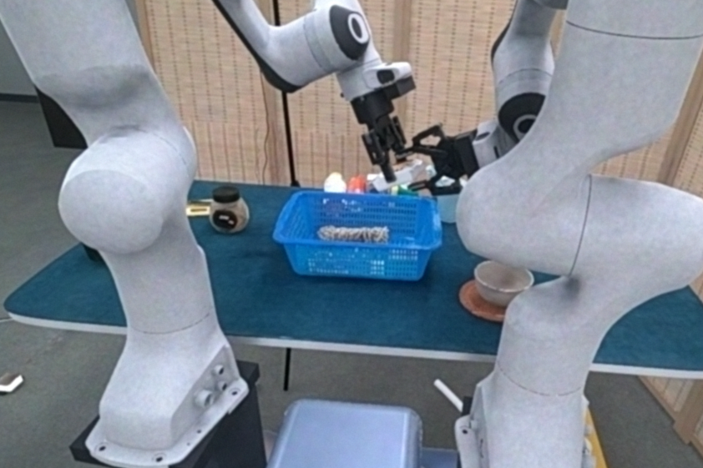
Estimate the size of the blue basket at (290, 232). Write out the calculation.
Actual size ≈ 34.6 cm
Edges: (274, 230), (441, 239)
Size in pixels = √((441 − 274)² + (239 − 230)²) = 167 px
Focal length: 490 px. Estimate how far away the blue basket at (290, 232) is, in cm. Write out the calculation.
Depth = focal length × actual size / size in pixels = 490 × 34.6 / 167 = 101.5 cm
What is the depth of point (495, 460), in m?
0.579
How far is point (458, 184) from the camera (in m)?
0.941
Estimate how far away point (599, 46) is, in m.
0.377
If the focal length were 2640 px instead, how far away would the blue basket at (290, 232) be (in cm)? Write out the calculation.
Depth = focal length × actual size / size in pixels = 2640 × 34.6 / 167 = 547.0 cm
